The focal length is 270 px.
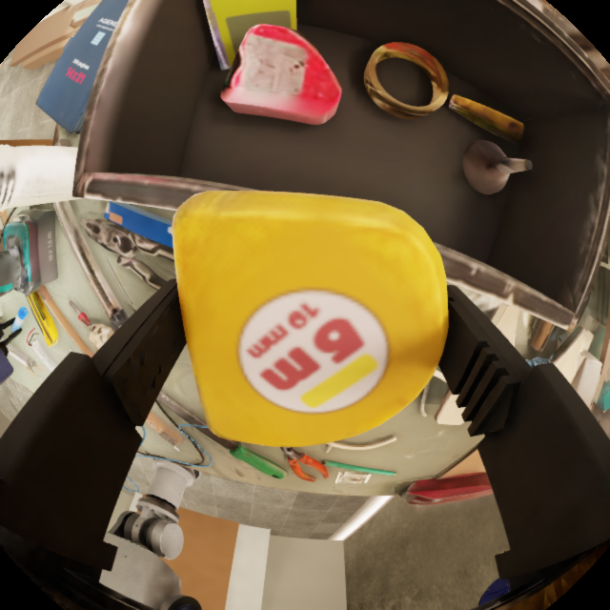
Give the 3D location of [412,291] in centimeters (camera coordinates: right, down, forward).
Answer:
(2.2, -0.3, 5.2)

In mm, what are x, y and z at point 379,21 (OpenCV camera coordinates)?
(69, -260, 139)

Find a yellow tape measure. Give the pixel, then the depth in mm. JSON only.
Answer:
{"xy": [348, 308], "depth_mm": 55}

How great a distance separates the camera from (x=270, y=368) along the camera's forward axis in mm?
62

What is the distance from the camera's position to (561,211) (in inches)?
6.14

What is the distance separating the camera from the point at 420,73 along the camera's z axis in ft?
0.61

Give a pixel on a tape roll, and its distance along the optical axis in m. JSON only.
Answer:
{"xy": [431, 70], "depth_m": 0.175}

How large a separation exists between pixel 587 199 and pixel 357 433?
267 mm

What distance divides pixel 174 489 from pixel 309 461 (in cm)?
45.9

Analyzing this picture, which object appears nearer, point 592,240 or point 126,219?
point 592,240

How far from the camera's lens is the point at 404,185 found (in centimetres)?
24.0

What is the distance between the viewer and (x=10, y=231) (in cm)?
20.2

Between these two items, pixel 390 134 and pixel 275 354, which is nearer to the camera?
pixel 275 354

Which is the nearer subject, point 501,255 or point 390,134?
point 390,134

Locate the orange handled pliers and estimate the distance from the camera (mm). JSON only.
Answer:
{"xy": [305, 477], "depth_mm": 429}

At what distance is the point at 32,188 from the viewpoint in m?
0.14

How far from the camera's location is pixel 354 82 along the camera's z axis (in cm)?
19.8

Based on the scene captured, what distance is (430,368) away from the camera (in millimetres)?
60

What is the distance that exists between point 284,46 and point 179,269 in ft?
0.67

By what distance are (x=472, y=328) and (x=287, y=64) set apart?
22.2 cm
